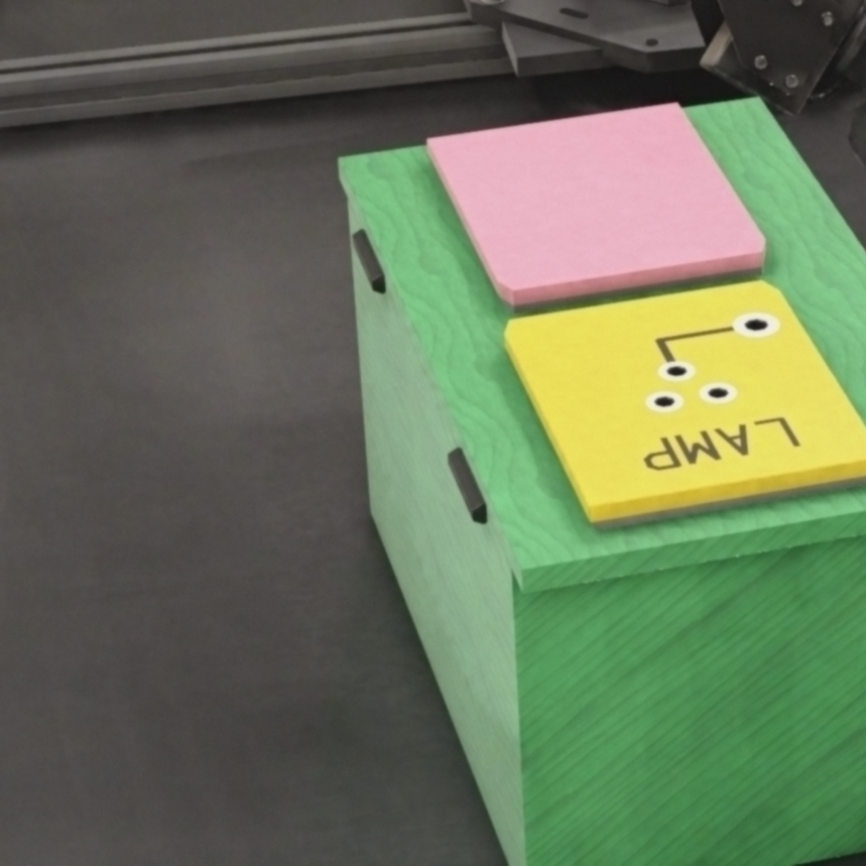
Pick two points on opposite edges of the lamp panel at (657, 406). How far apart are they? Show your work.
Real span ≈ 8.1 cm
Edges: (544, 426), (834, 377)
Apparent span = sqrt((834 - 544)^2 + (426 - 377)^2) = 294 px
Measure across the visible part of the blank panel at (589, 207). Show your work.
Real span ≈ 8.1 cm
Edges: (464, 227), (730, 185)
Apparent span = sqrt((730 - 464)^2 + (227 - 185)^2) = 269 px
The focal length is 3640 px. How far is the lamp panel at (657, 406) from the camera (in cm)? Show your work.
Distance = focal length * real span / apparent span = 3640 * 8.1 / 294 = 100.3 cm
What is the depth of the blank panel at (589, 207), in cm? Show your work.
Distance = focal length * real span / apparent span = 3640 * 8.1 / 269 = 109.6 cm
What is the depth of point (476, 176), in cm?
109.3
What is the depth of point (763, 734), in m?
0.99
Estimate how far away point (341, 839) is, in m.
1.03
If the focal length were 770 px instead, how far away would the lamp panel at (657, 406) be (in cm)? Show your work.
Distance = focal length * real span / apparent span = 770 * 8.1 / 294 = 21.2 cm
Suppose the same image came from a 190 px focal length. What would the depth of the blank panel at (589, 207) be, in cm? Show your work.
Distance = focal length * real span / apparent span = 190 * 8.1 / 269 = 5.7 cm
